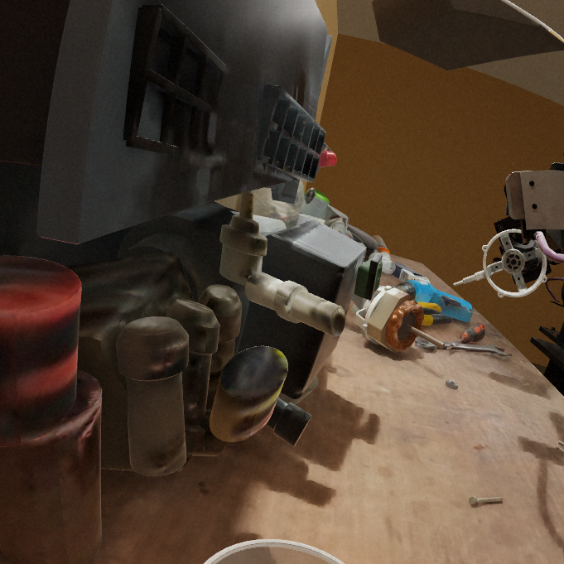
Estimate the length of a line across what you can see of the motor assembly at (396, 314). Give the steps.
True span: about 8.5 cm
Edges: (394, 287), (400, 351)
Apparent span = sqrt((400 - 394)^2 + (351 - 287)^2) = 64 px
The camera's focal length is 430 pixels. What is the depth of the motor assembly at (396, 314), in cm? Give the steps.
Distance from the camera = focal length * true span / apparent span = 430 * 8.5 / 64 = 57.1 cm
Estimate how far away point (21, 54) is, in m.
0.13
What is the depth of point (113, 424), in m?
0.20
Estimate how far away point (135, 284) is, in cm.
21.3
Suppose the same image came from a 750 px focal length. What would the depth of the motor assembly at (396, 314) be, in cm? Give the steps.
Distance from the camera = focal length * true span / apparent span = 750 * 8.5 / 64 = 99.6 cm
